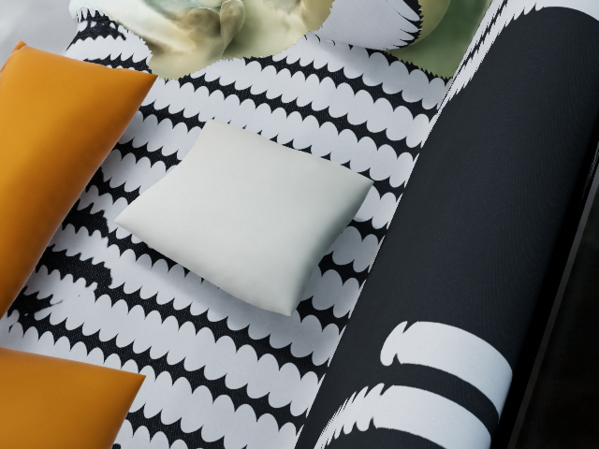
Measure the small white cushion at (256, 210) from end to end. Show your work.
Physical span ≈ 20.7 cm
Endpoints: (177, 164), (326, 252)
Apparent span = √((326 - 177)² + (252 - 164)²) = 173 px
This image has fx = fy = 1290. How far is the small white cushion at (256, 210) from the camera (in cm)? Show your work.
Depth = focal length × physical span / apparent span = 1290 × 20.7 / 173 = 154.4 cm
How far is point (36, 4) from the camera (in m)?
2.37
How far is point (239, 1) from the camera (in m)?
1.70
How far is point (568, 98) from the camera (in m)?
1.28
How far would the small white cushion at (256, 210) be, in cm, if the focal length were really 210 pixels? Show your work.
Depth = focal length × physical span / apparent span = 210 × 20.7 / 173 = 25.1 cm
